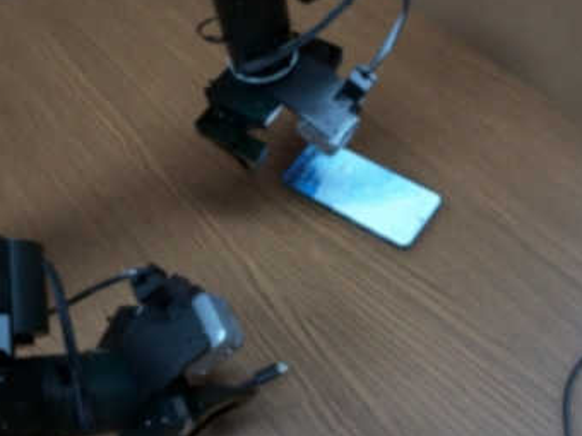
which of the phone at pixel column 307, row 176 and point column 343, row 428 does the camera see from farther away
the phone at pixel column 307, row 176
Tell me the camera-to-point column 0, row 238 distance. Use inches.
14.9 in
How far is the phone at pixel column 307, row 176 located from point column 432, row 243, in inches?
5.8 in
